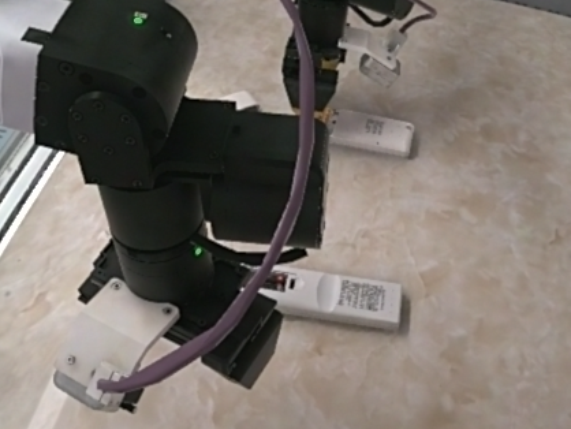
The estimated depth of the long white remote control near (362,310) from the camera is 675 millimetres.
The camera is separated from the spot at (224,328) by 296 millimetres.
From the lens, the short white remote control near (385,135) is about 842 millimetres away.
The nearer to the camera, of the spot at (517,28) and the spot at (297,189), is the spot at (297,189).
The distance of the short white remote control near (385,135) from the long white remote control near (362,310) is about 254 millimetres.
